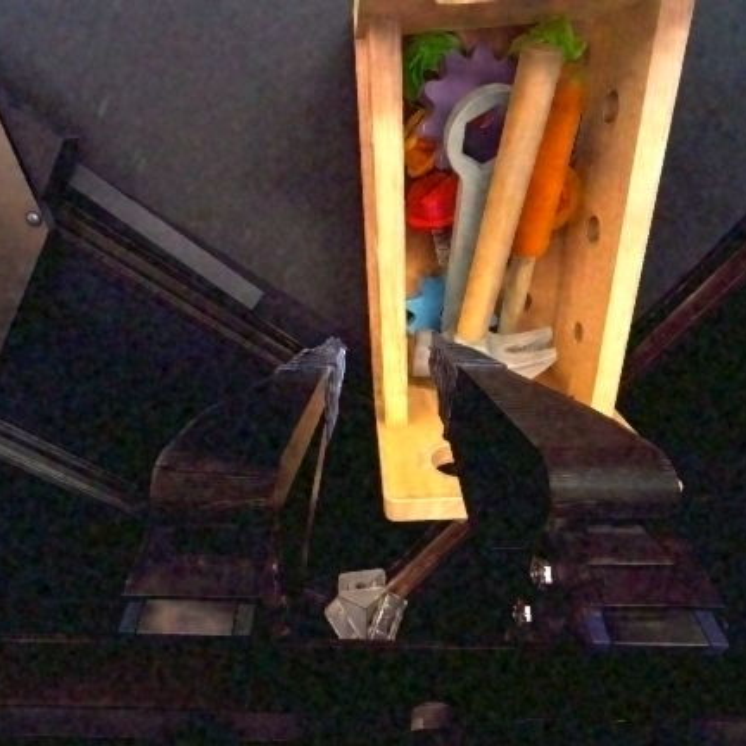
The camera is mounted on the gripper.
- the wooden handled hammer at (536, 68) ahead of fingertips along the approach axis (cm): 8.6
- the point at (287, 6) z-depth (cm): 24.6
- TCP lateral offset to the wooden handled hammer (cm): 5.3 right
